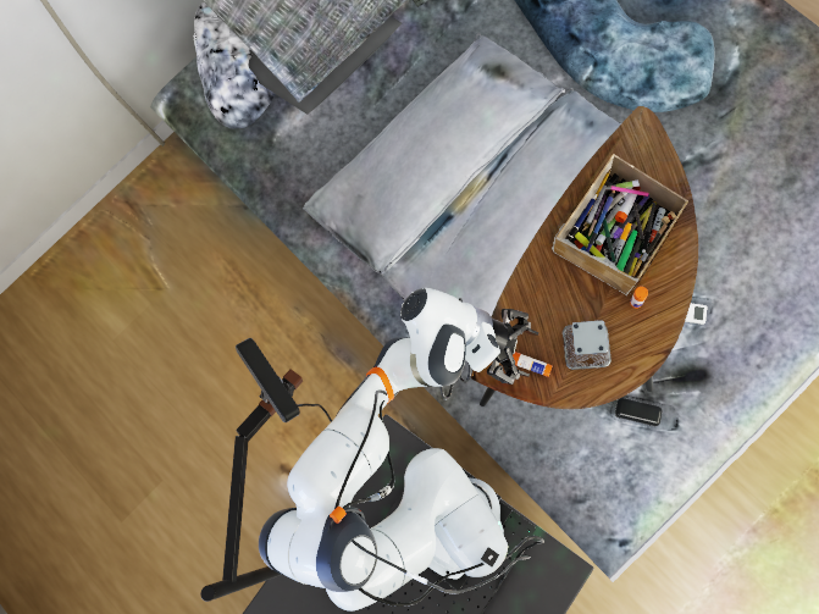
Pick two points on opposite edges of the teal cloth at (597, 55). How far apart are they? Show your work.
True span ~ 29.0 cm
Opposite edges: (582, 87), (621, 8)
Apparent span = sqrt((621 - 582)**2 + (87 - 8)**2) = 88 px
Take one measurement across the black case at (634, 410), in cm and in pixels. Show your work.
True span ~ 12.6 cm
Opposite edges: (615, 406), (661, 417)
Apparent span = sqrt((661 - 615)**2 + (417 - 406)**2) = 47 px
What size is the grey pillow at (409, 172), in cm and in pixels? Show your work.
True span ~ 76.2 cm
Opposite edges: (340, 242), (521, 61)
Apparent span = sqrt((521 - 340)**2 + (242 - 61)**2) = 256 px
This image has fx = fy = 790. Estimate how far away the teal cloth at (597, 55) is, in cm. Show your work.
Distance = focal length * true span / apparent span = 790 * 29.0 / 88 = 260.3 cm
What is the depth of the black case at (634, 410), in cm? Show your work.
Distance = focal length * true span / apparent span = 790 * 12.6 / 47 = 211.8 cm
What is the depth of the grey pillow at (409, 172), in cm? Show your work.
Distance = focal length * true span / apparent span = 790 * 76.2 / 256 = 235.1 cm
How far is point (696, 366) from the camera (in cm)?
221.6
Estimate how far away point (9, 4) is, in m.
2.23
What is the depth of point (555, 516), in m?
2.17
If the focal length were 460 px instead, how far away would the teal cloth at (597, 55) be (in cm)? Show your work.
Distance = focal length * true span / apparent span = 460 * 29.0 / 88 = 151.6 cm
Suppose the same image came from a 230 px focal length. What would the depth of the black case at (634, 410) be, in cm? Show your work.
Distance = focal length * true span / apparent span = 230 * 12.6 / 47 = 61.7 cm
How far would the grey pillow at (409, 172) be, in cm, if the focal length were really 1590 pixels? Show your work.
Distance = focal length * true span / apparent span = 1590 * 76.2 / 256 = 473.3 cm
